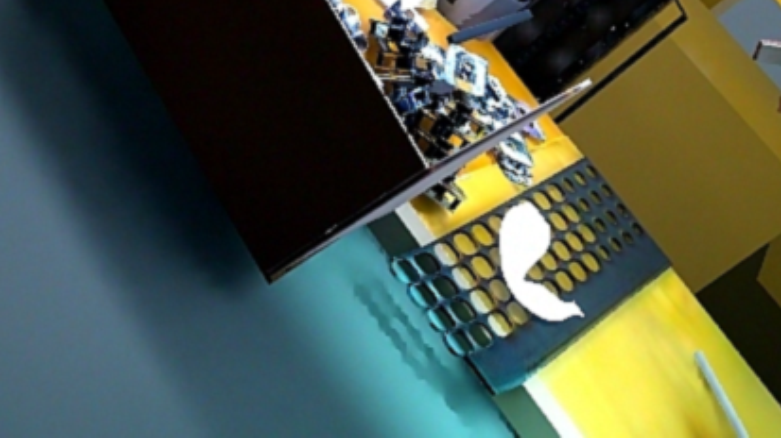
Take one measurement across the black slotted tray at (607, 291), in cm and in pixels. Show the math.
Real span: about 12.7 cm
Opposite edges: (485, 212), (583, 335)
Apparent span = sqrt((583 - 485)^2 + (335 - 212)^2) = 157 px
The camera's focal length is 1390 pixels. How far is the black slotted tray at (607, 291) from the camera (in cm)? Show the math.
Distance from the camera = focal length * real span / apparent span = 1390 * 12.7 / 157 = 112.4 cm
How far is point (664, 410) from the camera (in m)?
1.156
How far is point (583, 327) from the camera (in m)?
1.138
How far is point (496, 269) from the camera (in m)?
1.095
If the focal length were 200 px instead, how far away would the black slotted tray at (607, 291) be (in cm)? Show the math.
Distance from the camera = focal length * real span / apparent span = 200 * 12.7 / 157 = 16.2 cm
